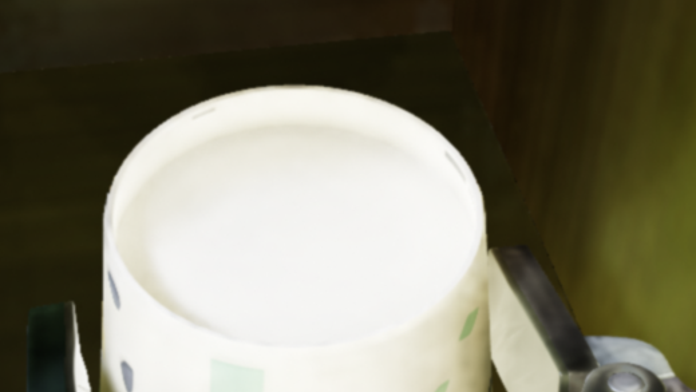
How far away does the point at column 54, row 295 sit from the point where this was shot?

Estimated at 34.2 cm.

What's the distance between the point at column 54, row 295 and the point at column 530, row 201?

Looks like 13.2 cm.

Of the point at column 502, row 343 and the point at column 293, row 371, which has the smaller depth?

the point at column 293, row 371

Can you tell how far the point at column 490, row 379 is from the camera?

About 22.4 cm.

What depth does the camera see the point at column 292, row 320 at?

19.9 cm from the camera.

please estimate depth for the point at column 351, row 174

I'd say 22.4 cm.

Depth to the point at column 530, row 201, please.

Maybe 36.8 cm.

